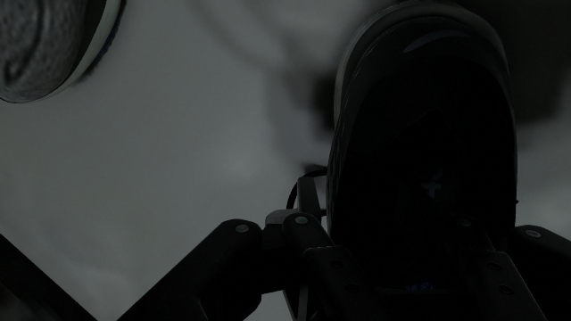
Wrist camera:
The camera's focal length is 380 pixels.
How far do you reckon point (67,162) is from point (193,292) (centimeters)? Round it. Format: JSON
Answer:
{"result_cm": 26}
Could you estimate how far point (136,102) is from the camera (centimeters)? Round it. Format: JSON
Answer:
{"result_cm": 26}
How far is point (472,296) from me, looking through this camera (centimeters)? Round it. Format: JSON
Answer:
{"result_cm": 9}
